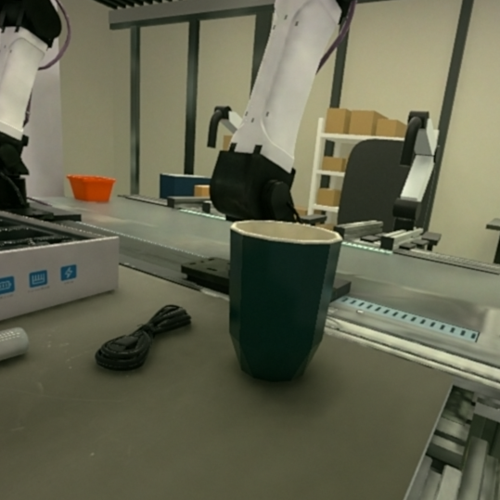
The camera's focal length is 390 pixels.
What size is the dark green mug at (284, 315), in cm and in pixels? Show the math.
Physical size ≈ 12.9 cm
Endpoints: (283, 381), (286, 222)
Apparent size = √((286 - 283)² + (381 - 222)²) = 159 px
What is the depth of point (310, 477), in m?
0.21
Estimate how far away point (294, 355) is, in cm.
28.5
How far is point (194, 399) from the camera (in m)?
0.26
